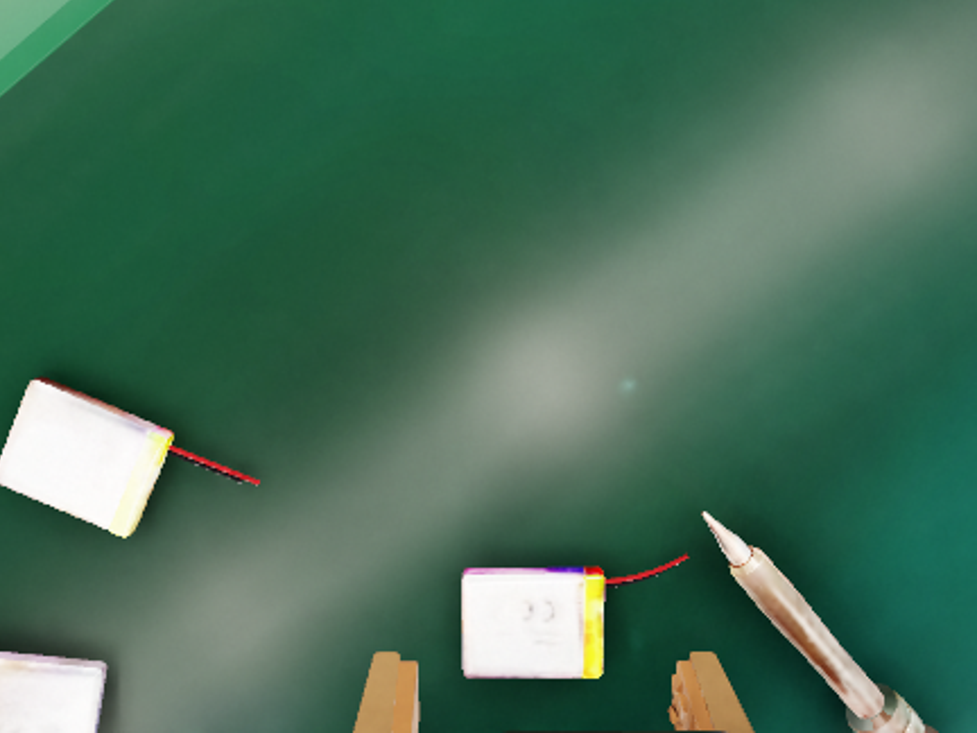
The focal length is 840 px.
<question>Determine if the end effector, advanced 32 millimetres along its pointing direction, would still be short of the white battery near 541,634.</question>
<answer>no</answer>
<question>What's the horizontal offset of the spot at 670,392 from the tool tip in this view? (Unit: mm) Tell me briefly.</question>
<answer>From here, 25 millimetres to the right.</answer>
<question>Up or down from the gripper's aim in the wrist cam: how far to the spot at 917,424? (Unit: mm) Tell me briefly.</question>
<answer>34 millimetres up in the wrist view.</answer>
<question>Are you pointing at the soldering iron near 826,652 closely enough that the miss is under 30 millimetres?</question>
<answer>no</answer>
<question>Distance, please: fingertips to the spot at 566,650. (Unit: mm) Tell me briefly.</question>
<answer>Estimated at 22 millimetres.</answer>
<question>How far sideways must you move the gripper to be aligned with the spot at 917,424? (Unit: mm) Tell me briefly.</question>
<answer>73 millimetres to the right to line up with the spot at 917,424.</answer>
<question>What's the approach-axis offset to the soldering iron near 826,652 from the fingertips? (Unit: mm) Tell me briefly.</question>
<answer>About 13 millimetres, forward only.</answer>
